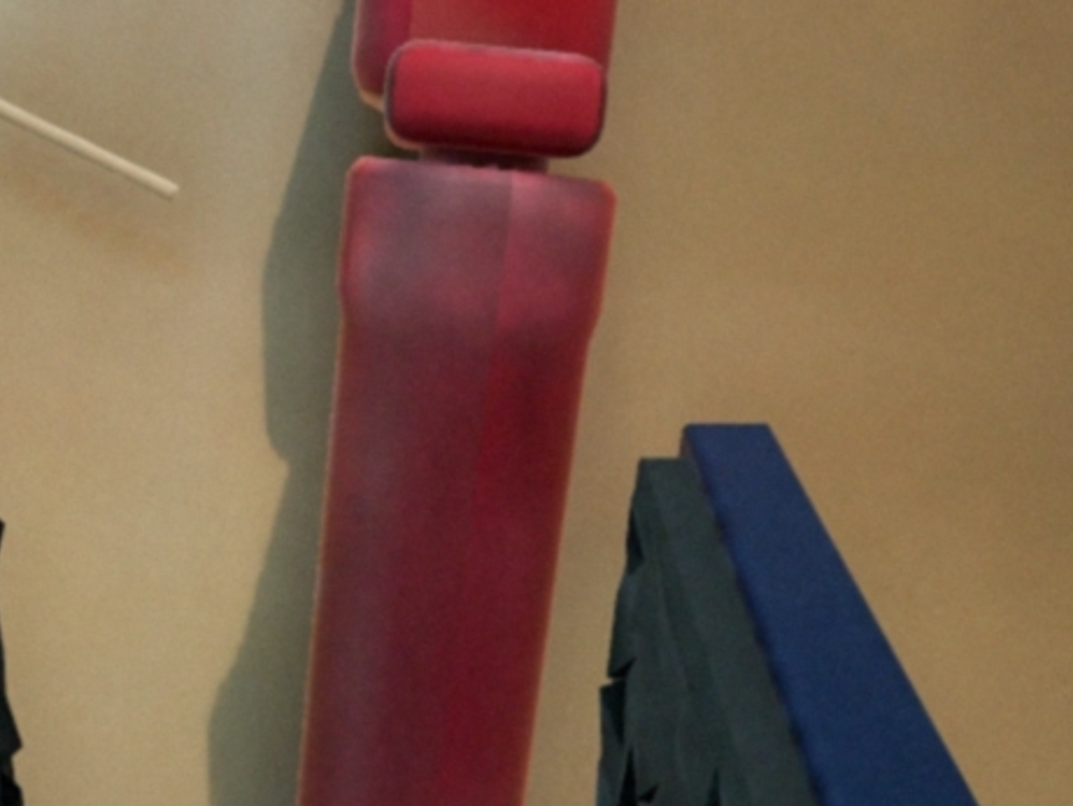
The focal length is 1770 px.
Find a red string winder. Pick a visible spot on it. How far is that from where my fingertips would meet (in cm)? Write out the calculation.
Where the fingertips would meet: pixel (308, 684), depth: about 8.2 cm
Red string winder: pixel (403, 618), depth: about 9.8 cm
Forward = object depth - fingertip depth = 9.8 - 8.2 = 1.6 cm
Right of the fingertips: about 0.5 cm
Down from the fingertips: about -0.3 cm
Straight-line distance = sqrt(forward^2 + right^2 + down^2) = sqrt(1.6^2 + 0.5^2 + (-0.3)^2) = 1.7 cm
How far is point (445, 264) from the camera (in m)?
0.093
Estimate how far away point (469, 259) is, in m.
0.093
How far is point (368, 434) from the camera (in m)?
0.097
